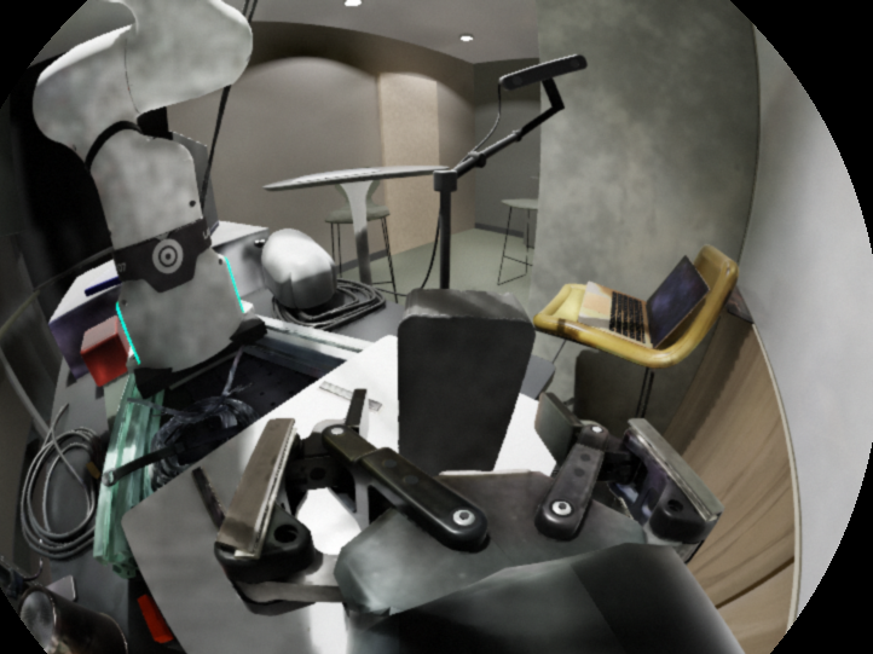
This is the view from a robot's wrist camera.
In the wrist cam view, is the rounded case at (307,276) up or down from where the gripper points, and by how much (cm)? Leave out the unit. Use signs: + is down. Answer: -3.9
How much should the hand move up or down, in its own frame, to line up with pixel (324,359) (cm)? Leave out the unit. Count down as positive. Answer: 3.5
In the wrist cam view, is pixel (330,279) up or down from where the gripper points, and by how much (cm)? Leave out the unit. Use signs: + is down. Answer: -2.9
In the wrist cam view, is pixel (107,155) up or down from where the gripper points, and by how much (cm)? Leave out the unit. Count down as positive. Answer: -19.2
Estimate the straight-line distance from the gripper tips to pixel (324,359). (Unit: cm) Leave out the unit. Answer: 19.7
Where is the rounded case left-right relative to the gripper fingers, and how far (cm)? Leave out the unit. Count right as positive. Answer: -17.1
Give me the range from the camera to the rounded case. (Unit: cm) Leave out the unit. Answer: 46.7
